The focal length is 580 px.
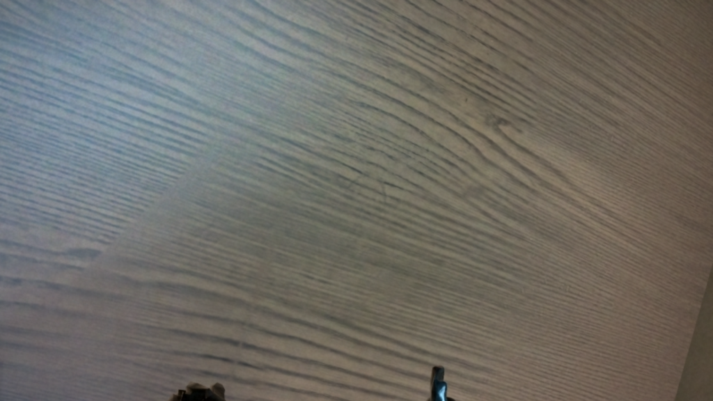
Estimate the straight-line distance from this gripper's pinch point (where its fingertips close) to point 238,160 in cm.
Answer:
25.1

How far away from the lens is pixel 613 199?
1.475 ft

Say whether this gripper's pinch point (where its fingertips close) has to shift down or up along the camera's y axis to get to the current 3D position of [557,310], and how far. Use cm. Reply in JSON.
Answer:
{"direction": "down", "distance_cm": 4.4}

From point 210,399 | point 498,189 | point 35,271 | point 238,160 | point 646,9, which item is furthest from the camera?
point 646,9

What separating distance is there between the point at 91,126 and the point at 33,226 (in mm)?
57

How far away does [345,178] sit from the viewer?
0.357 metres

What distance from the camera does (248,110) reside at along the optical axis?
0.331 m

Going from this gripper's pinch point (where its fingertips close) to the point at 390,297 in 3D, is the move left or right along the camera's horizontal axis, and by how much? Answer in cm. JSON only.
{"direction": "right", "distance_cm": 2.5}

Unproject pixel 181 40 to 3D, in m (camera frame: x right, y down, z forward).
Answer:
(-0.095, -0.087, 0.315)

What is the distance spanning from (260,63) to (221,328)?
153mm

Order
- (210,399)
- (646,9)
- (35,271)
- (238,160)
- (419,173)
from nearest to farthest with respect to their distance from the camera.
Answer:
(210,399)
(35,271)
(238,160)
(419,173)
(646,9)

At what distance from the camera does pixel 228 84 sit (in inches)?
12.83

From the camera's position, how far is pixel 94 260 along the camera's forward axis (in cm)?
30.1

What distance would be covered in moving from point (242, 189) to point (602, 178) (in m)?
0.276

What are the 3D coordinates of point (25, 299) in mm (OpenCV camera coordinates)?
(-164, 49, 289)

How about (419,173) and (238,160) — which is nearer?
(238,160)

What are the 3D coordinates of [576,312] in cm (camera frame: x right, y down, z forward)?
(16.6, 8.5, 43.8)

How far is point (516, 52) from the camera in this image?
0.407 meters

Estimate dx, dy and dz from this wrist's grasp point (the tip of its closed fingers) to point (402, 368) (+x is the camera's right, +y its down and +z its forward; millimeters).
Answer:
(33, 71, 283)

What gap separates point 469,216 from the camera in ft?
1.297

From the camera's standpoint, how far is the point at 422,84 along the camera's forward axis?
37.7cm

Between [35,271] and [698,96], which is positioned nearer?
[35,271]

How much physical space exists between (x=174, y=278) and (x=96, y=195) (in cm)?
5.9

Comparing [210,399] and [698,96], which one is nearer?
[210,399]

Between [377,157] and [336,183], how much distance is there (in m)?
0.032

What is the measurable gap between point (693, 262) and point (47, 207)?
483 mm

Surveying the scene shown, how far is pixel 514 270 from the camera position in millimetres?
413
